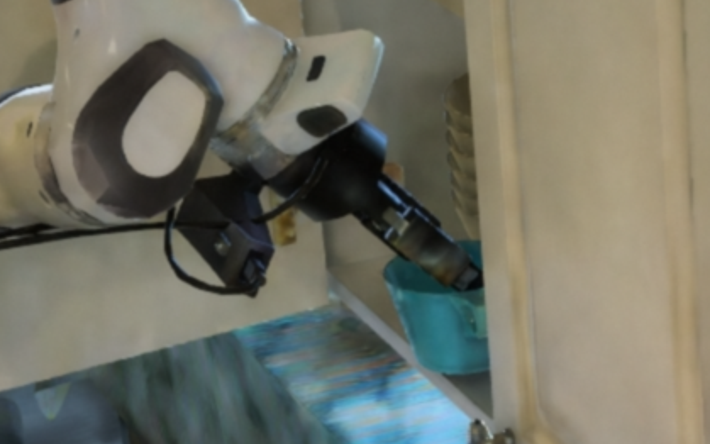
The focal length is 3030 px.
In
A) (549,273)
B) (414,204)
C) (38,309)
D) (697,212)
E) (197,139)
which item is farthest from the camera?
(38,309)

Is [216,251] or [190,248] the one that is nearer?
[216,251]

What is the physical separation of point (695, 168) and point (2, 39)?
0.687m

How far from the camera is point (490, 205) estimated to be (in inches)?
72.07

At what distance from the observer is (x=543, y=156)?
5.683 ft

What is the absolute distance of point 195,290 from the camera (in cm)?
219.3

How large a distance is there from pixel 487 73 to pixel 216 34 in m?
0.198

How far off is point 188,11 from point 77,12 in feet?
0.227

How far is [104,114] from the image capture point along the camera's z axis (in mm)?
1847

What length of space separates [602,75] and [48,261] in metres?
0.623

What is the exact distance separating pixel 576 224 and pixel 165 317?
1.821 feet

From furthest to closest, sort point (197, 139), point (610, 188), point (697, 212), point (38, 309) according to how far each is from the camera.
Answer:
point (38, 309) > point (197, 139) > point (610, 188) > point (697, 212)

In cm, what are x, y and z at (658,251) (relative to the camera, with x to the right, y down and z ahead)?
(16.0, 1.6, 159.8)

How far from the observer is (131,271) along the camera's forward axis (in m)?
2.165

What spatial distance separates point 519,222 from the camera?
1.804 meters

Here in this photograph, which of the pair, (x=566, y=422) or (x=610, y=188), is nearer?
(x=610, y=188)

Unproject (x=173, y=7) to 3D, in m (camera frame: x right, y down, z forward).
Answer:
(-0.112, -0.133, 1.884)

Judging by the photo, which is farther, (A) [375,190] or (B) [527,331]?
(A) [375,190]

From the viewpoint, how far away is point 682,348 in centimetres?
159.8

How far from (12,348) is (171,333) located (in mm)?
122

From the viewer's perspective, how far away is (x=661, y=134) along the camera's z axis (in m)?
1.565

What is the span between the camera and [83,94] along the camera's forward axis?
1.860 m

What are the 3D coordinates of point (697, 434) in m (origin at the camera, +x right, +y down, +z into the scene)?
(0.182, 0.113, 1.608)
